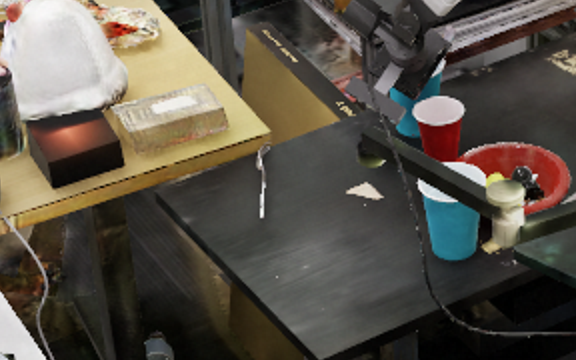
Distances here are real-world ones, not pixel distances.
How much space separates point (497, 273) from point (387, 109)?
28.3cm

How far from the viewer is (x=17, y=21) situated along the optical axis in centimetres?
298.9

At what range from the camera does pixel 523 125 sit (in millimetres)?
3018

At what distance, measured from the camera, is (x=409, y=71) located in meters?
2.780

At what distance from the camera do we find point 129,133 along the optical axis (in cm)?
295.7

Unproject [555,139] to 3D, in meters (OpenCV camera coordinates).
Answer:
(0.413, -0.064, 2.978)

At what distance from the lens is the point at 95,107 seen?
3.022 meters

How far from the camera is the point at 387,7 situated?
8.825 feet

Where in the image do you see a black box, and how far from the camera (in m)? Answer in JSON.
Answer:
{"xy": [77, 133], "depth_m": 2.947}

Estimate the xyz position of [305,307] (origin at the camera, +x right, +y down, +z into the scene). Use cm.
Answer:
(2.4, 17.6, 268.2)

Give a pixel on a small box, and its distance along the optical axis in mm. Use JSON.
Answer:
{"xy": [145, 123], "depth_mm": 2975}

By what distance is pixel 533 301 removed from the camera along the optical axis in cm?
276.9

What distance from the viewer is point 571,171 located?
290.3 cm

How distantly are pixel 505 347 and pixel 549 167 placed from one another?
92.8 cm

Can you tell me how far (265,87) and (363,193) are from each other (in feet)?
2.009
